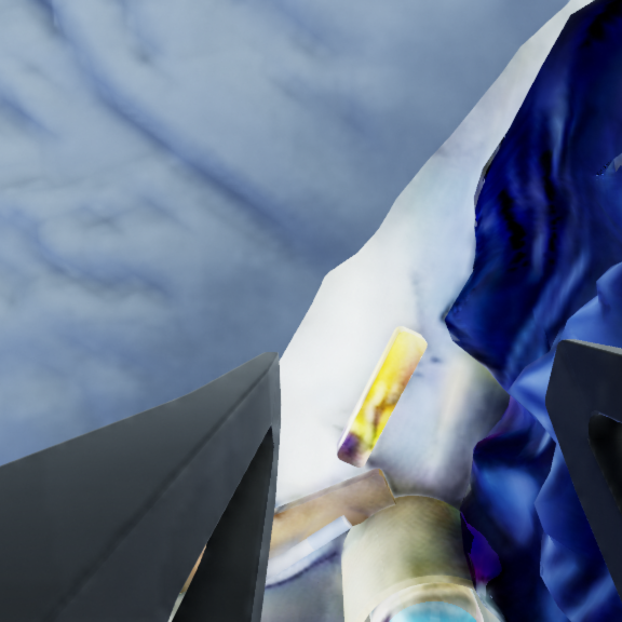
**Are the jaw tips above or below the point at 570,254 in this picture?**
below

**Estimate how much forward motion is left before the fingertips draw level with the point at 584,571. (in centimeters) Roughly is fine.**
5cm

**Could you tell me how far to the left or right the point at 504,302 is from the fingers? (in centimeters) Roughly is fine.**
8cm right

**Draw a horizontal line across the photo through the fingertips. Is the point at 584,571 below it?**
yes

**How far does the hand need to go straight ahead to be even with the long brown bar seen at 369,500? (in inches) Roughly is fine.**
6in

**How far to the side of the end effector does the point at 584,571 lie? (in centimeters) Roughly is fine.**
8cm right

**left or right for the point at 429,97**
right

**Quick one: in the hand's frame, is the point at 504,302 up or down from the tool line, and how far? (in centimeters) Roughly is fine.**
5cm down

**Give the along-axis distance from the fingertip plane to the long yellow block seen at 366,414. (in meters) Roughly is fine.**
0.15m

